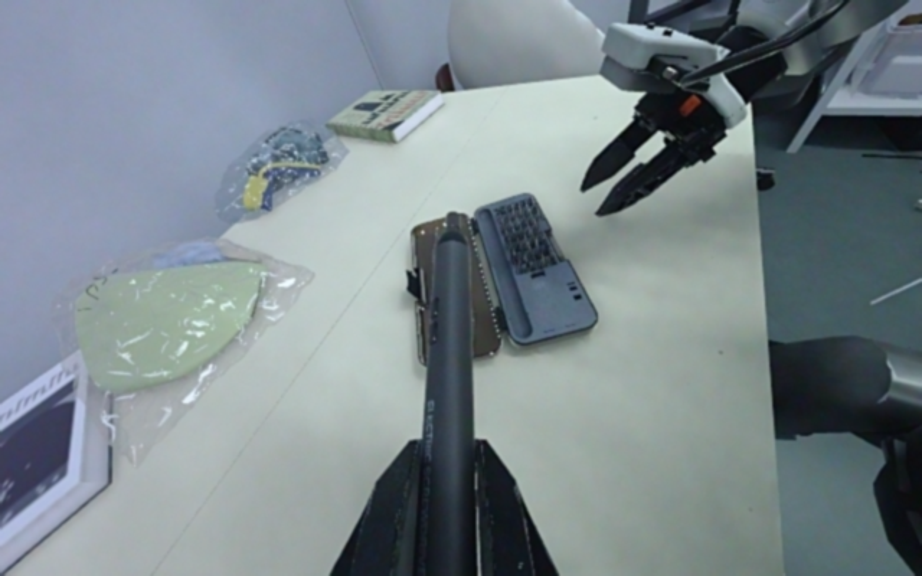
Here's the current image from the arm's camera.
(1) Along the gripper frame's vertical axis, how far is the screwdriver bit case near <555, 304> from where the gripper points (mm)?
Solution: 46 down
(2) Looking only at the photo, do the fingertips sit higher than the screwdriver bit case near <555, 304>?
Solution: no
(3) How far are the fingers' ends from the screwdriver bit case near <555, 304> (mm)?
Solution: 203
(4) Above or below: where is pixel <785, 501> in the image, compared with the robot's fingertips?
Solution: below
